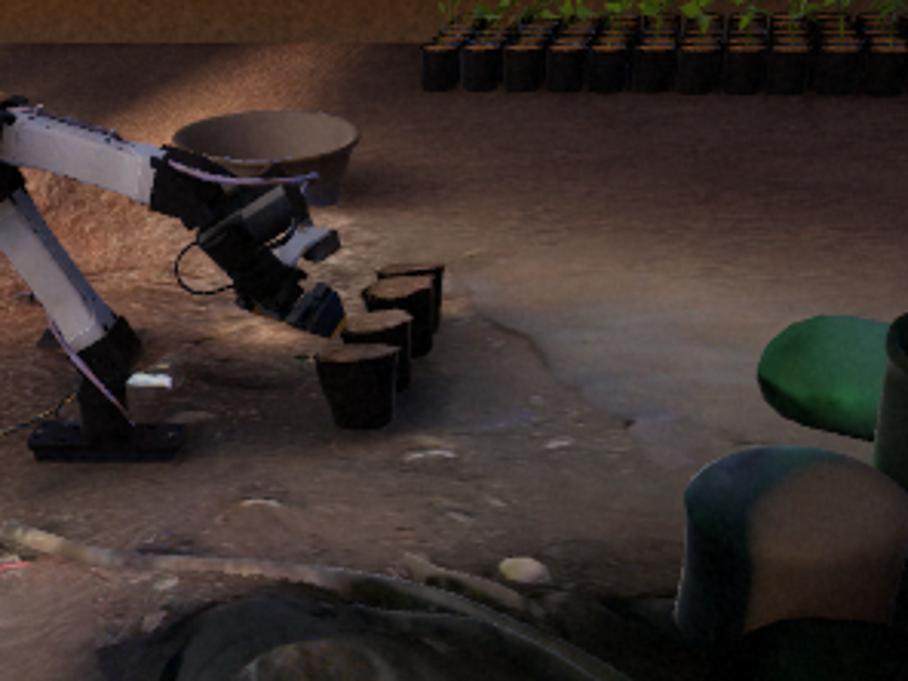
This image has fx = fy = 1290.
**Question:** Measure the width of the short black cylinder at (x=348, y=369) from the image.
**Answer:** about 0.3 ft

